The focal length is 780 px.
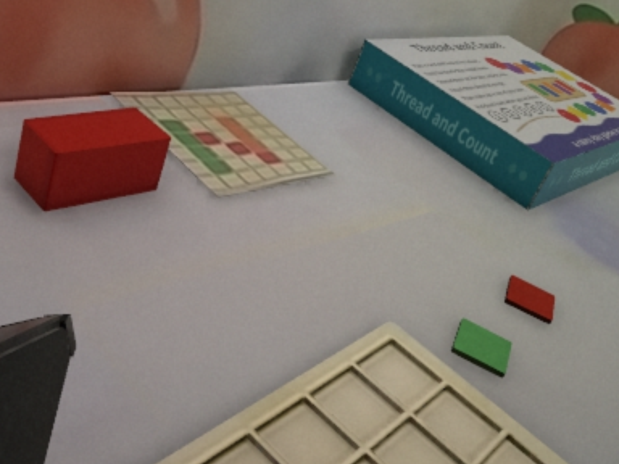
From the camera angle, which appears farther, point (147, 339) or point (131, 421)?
point (147, 339)

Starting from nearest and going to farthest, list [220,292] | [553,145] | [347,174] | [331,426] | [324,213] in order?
[331,426] → [220,292] → [324,213] → [347,174] → [553,145]

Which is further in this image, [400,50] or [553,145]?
[400,50]

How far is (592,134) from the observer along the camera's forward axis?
53.3 cm

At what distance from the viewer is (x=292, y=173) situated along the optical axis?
414mm

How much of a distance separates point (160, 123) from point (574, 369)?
0.788 feet

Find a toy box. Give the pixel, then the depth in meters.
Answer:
[476,110], 0.492 meters

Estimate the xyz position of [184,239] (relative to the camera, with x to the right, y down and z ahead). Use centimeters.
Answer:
(-5.4, 0.3, 33.9)

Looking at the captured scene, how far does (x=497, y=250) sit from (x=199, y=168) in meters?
0.168

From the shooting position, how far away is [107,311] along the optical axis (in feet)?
0.943

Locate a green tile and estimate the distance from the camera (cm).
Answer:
[492,355], 33.8 cm

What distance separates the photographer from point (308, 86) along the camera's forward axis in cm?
52.6

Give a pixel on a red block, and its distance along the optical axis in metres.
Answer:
(50, 165), 0.311 metres

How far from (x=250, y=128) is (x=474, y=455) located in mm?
230

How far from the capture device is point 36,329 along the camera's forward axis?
0.095 metres

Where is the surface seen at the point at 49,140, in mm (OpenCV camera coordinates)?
(-103, -36, 312)

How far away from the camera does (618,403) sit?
34.5 centimetres

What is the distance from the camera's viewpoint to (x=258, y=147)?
16.73 inches

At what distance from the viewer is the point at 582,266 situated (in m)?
0.443

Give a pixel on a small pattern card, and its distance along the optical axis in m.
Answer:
[239,144], 0.421 m
